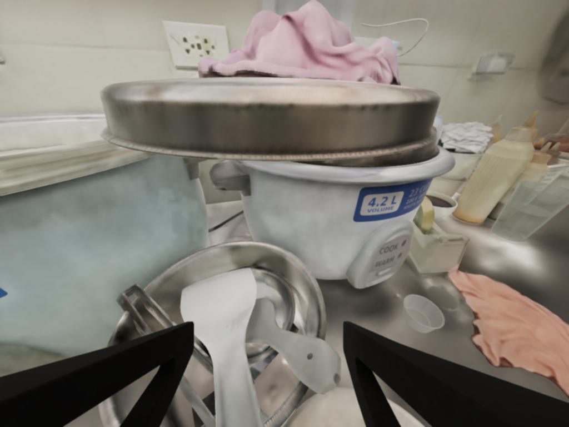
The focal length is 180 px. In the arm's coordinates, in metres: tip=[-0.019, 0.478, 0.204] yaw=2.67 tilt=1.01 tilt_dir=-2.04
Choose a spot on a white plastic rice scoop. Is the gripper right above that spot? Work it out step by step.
White plastic rice scoop: at (309, 360)
Going straight down, the gripper lands at: (277, 418)
Offset right in the image ≈ 0.026 m
Offset up in the image ≈ 0.011 m
Image right, in the arm's axes = (cos(yaw), sin(yaw)) = (cos(2.67), sin(2.67)) = (-0.891, 0.454)
Image up, in the arm's axes = (-sin(yaw), cos(yaw)) = (-0.454, -0.891)
Move = offset right · image right + offset up · image up = 0.026 · (-0.891, 0.454) + 0.011 · (-0.454, -0.891) = (-0.028, 0.002) m
Goal = tip + move = (-0.019, 0.478) + (-0.028, 0.002) = (-0.047, 0.480) m
Distance to move = √((-0.028)² + 0.002²) = 0.028 m
Lined up (within 0.02 m)? 0.028 ≥ 0.02, so no
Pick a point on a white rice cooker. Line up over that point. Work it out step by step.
White rice cooker: at (300, 214)
Going straight down, the gripper lands at: (277, 418)
Offset right in the image ≈ 0.027 m
Offset up in the image ≈ 0.153 m
Image right, in the arm's axes = (cos(yaw), sin(yaw)) = (cos(2.67), sin(2.67)) = (-0.891, 0.454)
Image up, in the arm's axes = (-sin(yaw), cos(yaw)) = (-0.454, -0.891)
Move = offset right · image right + offset up · image up = 0.027 · (-0.891, 0.454) + 0.153 · (-0.454, -0.891) = (-0.094, -0.124) m
Goal = tip + move = (-0.019, 0.478) + (-0.094, -0.124) = (-0.113, 0.354) m
Distance to move = √((-0.094)² + (-0.124)²) = 0.156 m
Lined up before the move (within 0.02 m)? 0.156 ≥ 0.02, so no
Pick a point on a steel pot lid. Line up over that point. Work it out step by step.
Steel pot lid: at (327, 126)
Going straight down, the gripper lands at: (277, 418)
Offset right in the image ≈ 0.033 m
Offset up in the image ≈ 0.079 m
Image right, in the arm's axes = (cos(yaw), sin(yaw)) = (cos(2.67), sin(2.67)) = (-0.891, 0.454)
Image up, in the arm's axes = (-sin(yaw), cos(yaw)) = (-0.454, -0.891)
Move = offset right · image right + offset up · image up = 0.033 · (-0.891, 0.454) + 0.079 · (-0.454, -0.891) = (-0.065, -0.055) m
Goal = tip + move = (-0.019, 0.478) + (-0.065, -0.055) = (-0.084, 0.423) m
Distance to move = √((-0.065)² + (-0.055)²) = 0.085 m
Lined up before the move (within 0.02 m)? 0.085 ≥ 0.02, so no
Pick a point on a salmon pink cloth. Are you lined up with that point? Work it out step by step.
Salmon pink cloth: at (502, 327)
Going straight down, the gripper lands at: (277, 418)
Offset right in the image ≈ 0.332 m
Offset up in the image ≈ 0.091 m
Image right, in the arm's axes = (cos(yaw), sin(yaw)) = (cos(2.67), sin(2.67)) = (-0.891, 0.454)
Image up, in the arm's axes = (-sin(yaw), cos(yaw)) = (-0.454, -0.891)
Move = offset right · image right + offset up · image up = 0.332 · (-0.891, 0.454) + 0.091 · (-0.454, -0.891) = (-0.337, 0.070) m
Goal = tip + move = (-0.019, 0.478) + (-0.337, 0.070) = (-0.356, 0.548) m
Distance to move = √((-0.337)² + 0.070²) = 0.344 m
Lined up (within 0.02 m)? 0.344 ≥ 0.02, so no
